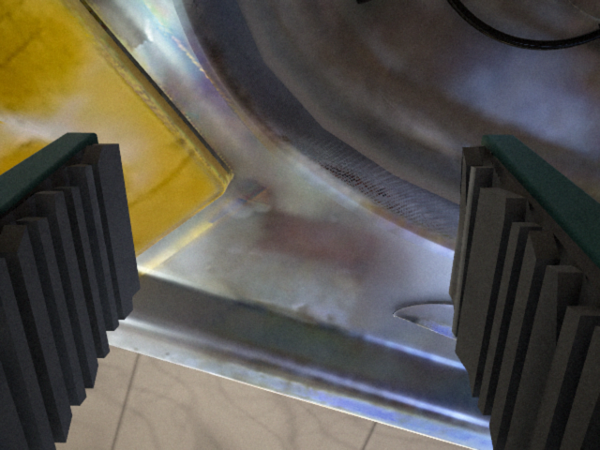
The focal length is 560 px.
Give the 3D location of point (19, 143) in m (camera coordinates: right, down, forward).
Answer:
(-0.103, -0.030, 0.203)

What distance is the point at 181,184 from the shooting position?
0.676 ft

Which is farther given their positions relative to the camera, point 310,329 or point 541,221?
point 310,329

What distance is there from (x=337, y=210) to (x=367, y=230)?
0.015 meters

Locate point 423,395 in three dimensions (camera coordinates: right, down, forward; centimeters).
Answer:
(5.5, 7.7, 25.0)

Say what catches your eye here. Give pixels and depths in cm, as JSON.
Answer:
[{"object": "dark-handled knife", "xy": [421, 313], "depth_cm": 24.1}, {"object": "black wire stove rack", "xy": [457, 6], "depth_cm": 27.8}]

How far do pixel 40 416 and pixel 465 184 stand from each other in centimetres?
5.3

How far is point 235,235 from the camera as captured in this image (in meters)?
0.235

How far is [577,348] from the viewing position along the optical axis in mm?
40

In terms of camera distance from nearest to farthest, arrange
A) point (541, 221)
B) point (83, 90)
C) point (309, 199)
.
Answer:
1. point (541, 221)
2. point (83, 90)
3. point (309, 199)

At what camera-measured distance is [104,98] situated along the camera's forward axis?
0.197m

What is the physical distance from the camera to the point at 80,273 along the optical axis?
0.064 meters

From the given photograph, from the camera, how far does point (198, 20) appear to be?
208 mm

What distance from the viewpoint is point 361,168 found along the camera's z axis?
25.1 centimetres

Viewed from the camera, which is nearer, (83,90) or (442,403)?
(83,90)

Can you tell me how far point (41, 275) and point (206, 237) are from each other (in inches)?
7.17

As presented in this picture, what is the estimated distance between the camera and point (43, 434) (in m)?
0.053

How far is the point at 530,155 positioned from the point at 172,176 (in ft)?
0.520
